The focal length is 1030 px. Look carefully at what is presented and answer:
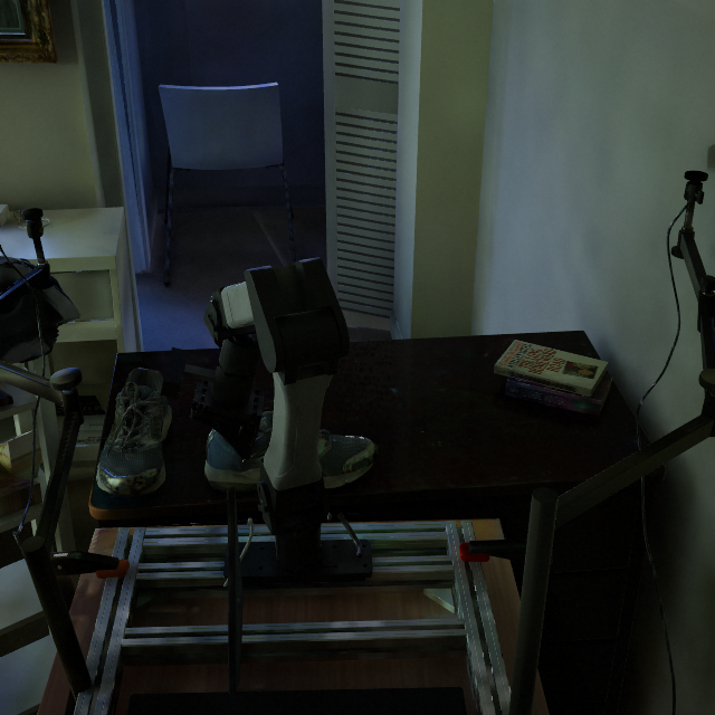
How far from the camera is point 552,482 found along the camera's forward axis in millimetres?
1610

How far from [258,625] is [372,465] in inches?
14.45

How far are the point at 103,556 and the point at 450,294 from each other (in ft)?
6.497

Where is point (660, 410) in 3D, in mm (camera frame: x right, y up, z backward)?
(518, -91, -1762)

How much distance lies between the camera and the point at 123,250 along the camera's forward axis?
283.1 centimetres

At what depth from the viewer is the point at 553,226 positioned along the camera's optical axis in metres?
2.329

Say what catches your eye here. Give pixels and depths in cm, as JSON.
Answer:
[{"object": "purple paperback book", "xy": [545, 398], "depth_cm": 180.1}, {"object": "grey shoe", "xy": [150, 415], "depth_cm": 160.5}]

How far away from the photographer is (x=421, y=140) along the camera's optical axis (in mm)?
2946

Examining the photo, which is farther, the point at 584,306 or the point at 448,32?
the point at 448,32

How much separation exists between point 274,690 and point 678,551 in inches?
32.15

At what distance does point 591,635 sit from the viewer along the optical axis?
1.792 metres

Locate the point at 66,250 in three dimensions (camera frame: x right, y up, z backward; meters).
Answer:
(-0.739, 0.271, -2.615)

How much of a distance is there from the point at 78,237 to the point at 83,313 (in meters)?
0.204

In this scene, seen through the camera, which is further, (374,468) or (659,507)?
(659,507)

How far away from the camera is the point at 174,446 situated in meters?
1.693

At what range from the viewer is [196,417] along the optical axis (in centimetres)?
148.8

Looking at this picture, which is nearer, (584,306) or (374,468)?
(374,468)

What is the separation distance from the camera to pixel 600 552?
1.699 meters
